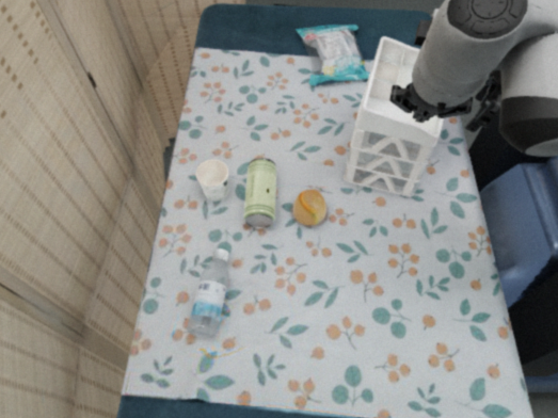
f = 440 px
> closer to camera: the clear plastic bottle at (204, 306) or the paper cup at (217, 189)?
The clear plastic bottle
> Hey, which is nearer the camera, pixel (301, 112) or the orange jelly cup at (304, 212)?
The orange jelly cup at (304, 212)
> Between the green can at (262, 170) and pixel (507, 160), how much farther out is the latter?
0.231 metres
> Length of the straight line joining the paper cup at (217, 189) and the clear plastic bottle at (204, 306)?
0.256 metres
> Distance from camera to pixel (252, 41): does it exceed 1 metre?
Yes
